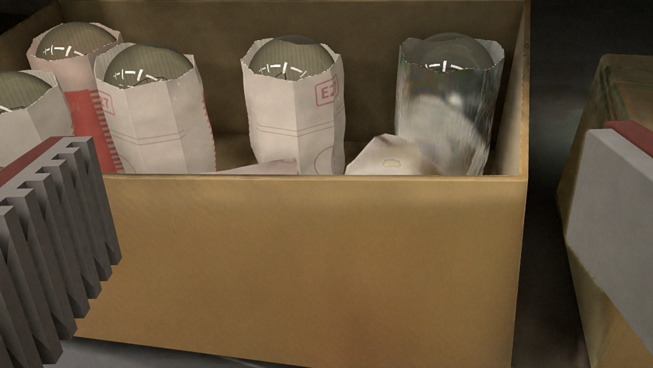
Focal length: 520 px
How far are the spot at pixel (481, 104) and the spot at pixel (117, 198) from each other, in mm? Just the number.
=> 168
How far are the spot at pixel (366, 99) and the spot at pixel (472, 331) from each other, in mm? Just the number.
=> 174
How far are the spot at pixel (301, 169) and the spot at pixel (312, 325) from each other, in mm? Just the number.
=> 97
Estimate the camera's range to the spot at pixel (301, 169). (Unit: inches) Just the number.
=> 10.9
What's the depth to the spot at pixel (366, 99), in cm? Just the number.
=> 32.5
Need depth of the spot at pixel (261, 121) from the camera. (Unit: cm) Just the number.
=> 26.2
